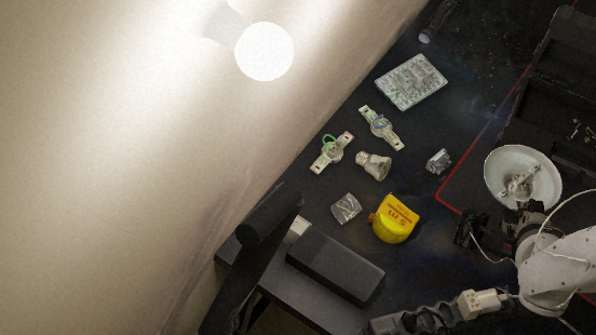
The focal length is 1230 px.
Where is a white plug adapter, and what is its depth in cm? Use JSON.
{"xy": [491, 300], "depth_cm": 194.3}
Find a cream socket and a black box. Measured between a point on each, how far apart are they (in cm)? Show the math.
Cream socket: pixel (376, 122), depth ≈ 216.2 cm
Black box: pixel (320, 265), depth ≈ 196.6 cm
Offset in the image plane ≈ 24.6 cm
Depth offset = 216.2 - 196.6 = 19.6 cm
Distance = sqrt(offset in the image plane^2 + depth offset^2) = sqrt(24.6^2 + 19.6^2) = 31.5 cm
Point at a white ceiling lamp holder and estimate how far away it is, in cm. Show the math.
Position in the image: (531, 178)
Edge pixels: (483, 178), (561, 178)
Span in pixels = 561 - 483 = 78 px
Actual span ≈ 13.9 cm
Distance = focal length * actual span / span in pixels = 1230 * 13.9 / 78 = 219.2 cm
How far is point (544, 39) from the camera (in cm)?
218.3
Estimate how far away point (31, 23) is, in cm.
93.0
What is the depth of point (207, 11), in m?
1.231
